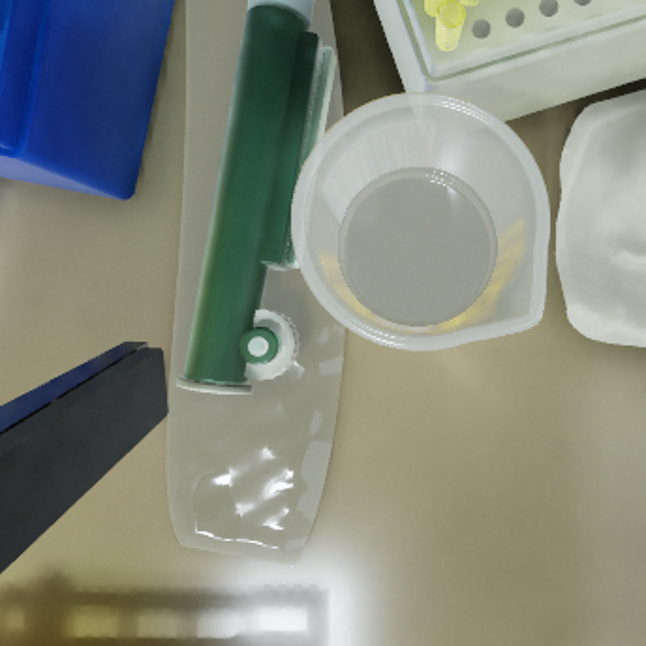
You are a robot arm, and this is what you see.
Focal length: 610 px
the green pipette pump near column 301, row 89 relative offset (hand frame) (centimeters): left by 4, up by 6 and forward by 11
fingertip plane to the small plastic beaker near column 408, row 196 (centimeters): 11
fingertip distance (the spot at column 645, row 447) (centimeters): 14
